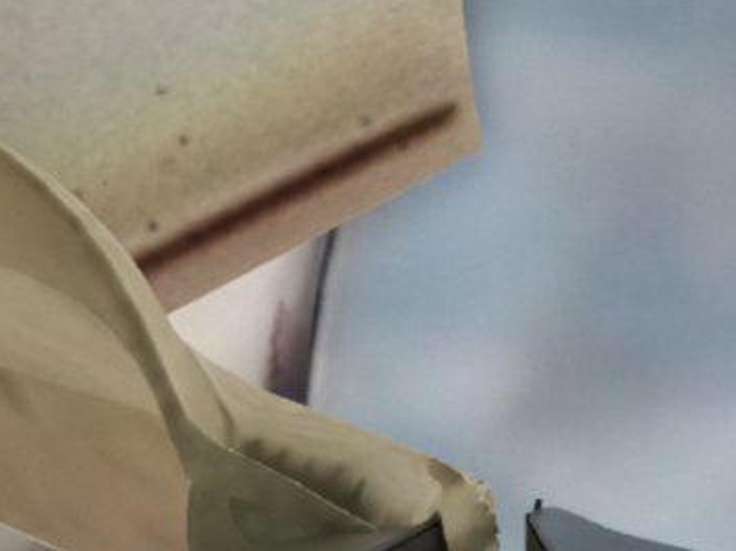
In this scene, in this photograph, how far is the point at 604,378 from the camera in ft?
1.103

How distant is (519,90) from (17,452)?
0.481 ft

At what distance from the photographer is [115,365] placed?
0.179 metres

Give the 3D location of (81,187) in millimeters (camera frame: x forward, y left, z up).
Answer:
(264, 58, 18)

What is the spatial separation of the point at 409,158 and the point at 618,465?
0.108 meters

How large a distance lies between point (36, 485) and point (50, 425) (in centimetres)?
2.2

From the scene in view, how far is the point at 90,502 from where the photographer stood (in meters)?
0.223

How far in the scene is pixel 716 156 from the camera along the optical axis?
1.074 ft

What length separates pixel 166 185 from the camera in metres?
0.272

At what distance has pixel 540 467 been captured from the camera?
0.333 m

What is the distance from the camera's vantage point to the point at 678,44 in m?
0.319

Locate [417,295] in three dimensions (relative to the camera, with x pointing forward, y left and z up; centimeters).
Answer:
(31.6, -1.3, -0.5)

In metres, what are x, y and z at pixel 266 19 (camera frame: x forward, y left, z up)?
(0.266, 0.021, 0.054)

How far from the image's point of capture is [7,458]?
234 millimetres

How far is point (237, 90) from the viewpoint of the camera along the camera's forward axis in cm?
27.0
